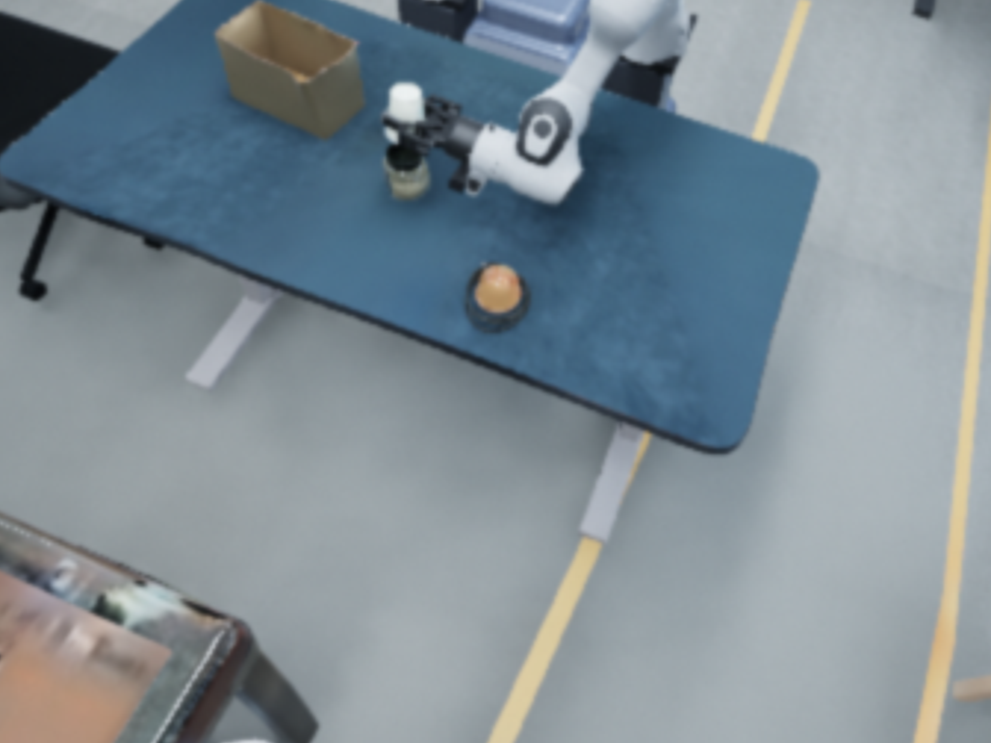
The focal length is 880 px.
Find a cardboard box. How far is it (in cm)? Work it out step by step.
Location: (325, 86)
Edges: (268, 114), (311, 20)
Size in the image = sqrt((311 - 268)^2 + (114 - 20)^2) = 103 px
True size: about 20.1 cm
Distance from the camera = focal length * true size / size in the image = 880 * 20.1 / 103 = 171.7 cm
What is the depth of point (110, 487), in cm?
203.0
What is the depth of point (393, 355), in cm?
230.7
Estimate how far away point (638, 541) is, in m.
2.074
